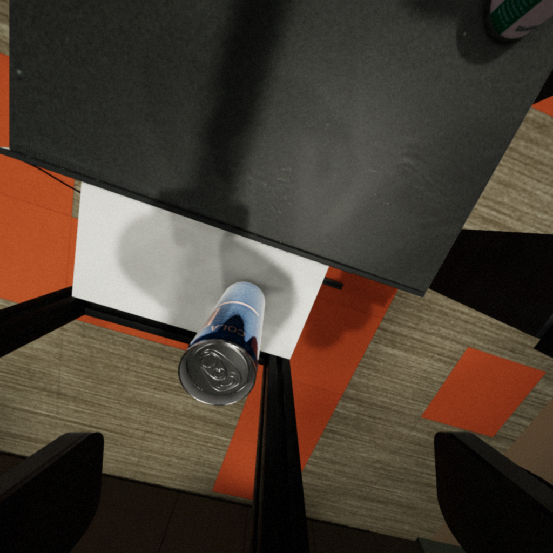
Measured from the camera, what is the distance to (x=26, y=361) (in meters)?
1.09

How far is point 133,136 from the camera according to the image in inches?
8.33

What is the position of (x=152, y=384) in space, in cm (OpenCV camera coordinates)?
(-67.9, 59.3, 114.1)

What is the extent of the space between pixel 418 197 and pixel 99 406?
5.610 feet

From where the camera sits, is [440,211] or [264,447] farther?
[440,211]

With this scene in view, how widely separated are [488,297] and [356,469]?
1555 mm

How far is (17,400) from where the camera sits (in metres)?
1.16

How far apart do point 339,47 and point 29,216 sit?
4.359ft

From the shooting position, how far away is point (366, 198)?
0.23 m

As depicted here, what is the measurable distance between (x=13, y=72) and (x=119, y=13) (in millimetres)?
117

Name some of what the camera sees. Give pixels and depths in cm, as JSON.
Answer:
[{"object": "blue can", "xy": [211, 376], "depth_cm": 14.1}]

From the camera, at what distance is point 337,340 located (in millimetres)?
1075

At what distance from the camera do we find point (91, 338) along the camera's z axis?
1.06 meters

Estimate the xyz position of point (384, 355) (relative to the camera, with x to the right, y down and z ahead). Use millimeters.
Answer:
(573, 416, 1101)

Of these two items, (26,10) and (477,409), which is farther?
(477,409)

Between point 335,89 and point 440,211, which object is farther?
point 440,211

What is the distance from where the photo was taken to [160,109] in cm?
20.6

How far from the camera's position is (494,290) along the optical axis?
34.5 cm
